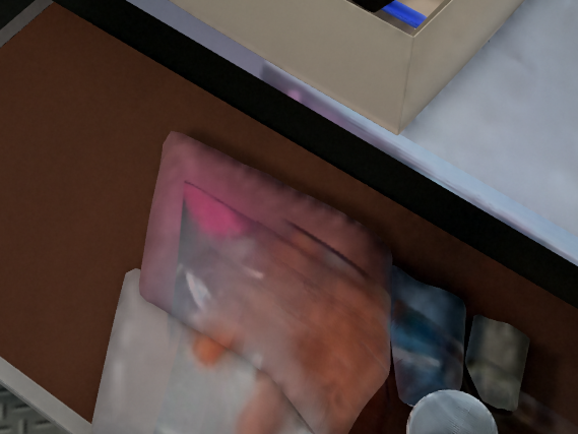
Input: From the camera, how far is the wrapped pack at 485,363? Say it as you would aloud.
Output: eight hundred sixty-two millimetres
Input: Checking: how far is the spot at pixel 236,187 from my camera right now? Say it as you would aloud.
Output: eight hundred sixty-three millimetres
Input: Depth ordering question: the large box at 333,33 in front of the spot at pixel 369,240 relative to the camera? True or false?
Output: true
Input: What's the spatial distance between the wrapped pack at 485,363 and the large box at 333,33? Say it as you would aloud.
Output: five hundred forty-seven millimetres
